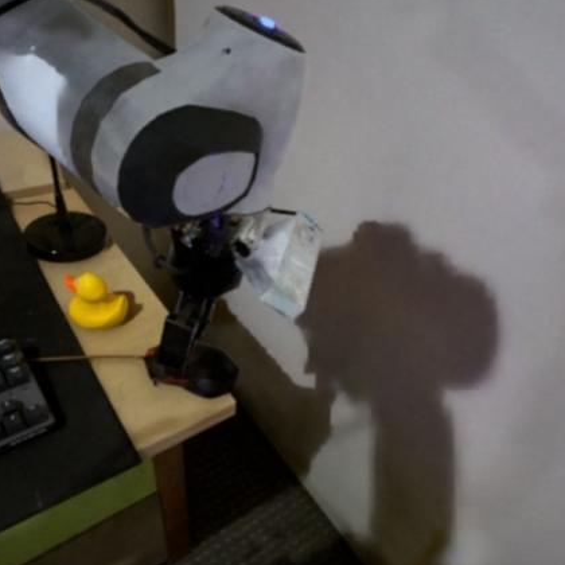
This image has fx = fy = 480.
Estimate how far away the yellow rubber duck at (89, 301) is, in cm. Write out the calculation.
Actual size ~ 7.3 cm
Edges: (70, 304), (126, 297)
Size in pixels = sqrt((126 - 70)**2 + (304 - 297)**2) = 56 px
Distance from the camera = focal length * actual size / size in pixels = 480 * 7.3 / 56 = 62.6 cm
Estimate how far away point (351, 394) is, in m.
0.980
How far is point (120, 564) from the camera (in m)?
0.977
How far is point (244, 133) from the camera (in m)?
0.315
